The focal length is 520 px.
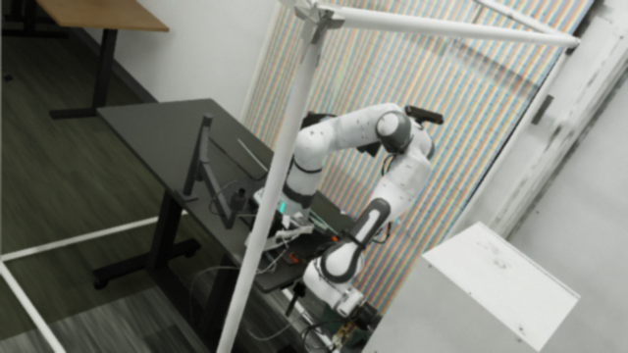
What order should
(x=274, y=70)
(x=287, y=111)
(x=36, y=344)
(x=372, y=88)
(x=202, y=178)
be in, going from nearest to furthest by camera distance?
(x=287, y=111) → (x=202, y=178) → (x=36, y=344) → (x=372, y=88) → (x=274, y=70)

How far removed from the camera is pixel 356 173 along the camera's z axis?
106.55 inches

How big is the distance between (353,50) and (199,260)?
1.42m

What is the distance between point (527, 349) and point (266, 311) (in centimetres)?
190.5

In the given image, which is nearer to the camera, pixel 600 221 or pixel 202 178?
pixel 202 178

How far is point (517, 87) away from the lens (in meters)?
2.08

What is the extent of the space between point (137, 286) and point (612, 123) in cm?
228.2

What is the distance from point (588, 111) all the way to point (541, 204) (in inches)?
18.74

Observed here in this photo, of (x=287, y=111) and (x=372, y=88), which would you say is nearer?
(x=287, y=111)

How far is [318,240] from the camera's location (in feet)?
6.20

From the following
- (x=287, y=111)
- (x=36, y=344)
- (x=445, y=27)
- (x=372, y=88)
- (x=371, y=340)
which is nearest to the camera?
(x=287, y=111)

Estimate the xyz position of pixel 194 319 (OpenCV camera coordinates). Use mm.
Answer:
(-554, 664, 2396)

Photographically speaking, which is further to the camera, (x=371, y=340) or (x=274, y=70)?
(x=274, y=70)

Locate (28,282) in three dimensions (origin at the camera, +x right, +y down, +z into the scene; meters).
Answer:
(-1.321, 0.493, 2.388)

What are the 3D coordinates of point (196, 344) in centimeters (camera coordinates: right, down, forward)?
(-55.3, 79.3, 243.0)

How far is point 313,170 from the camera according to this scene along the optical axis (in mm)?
1698

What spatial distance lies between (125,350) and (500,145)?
185.5 centimetres

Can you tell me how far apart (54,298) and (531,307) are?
2.10 meters

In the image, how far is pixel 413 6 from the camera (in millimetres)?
2334

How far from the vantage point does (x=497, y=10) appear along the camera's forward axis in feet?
6.21

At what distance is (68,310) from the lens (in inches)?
92.16

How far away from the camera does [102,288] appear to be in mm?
2480

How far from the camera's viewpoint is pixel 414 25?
38.55 inches
